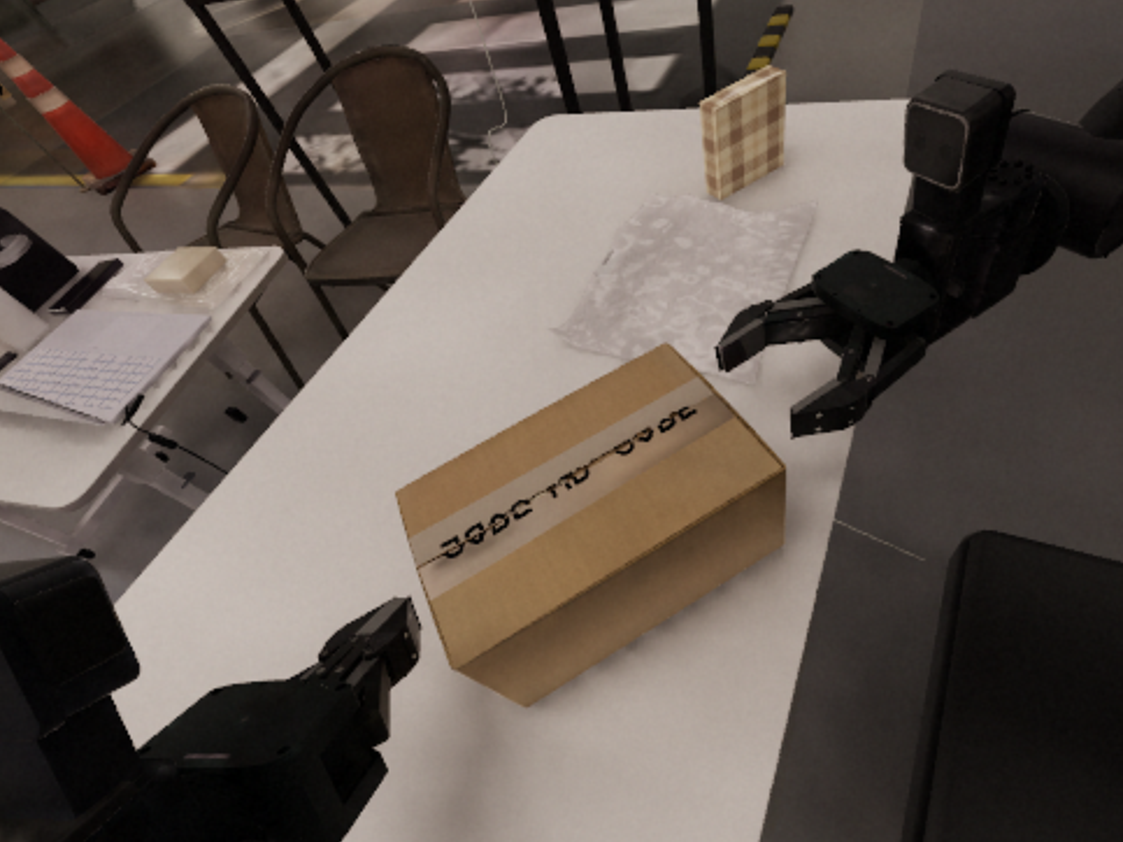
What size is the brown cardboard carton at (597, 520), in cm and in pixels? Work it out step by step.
Physical size ≈ 22.0 cm
Opposite edges: (432, 615), (755, 431)
Size in pixels = sqrt((755 - 432)^2 + (615 - 431)^2) = 372 px
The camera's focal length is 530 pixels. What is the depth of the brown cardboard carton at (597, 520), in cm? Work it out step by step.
Depth = focal length * physical size / size in pixels = 530 * 22.0 / 372 = 31.3 cm
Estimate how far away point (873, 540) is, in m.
1.210
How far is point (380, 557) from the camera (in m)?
0.465
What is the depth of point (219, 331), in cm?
93.1
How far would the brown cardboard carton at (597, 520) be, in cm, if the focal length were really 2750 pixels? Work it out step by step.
Depth = focal length * physical size / size in pixels = 2750 * 22.0 / 372 = 162.6 cm
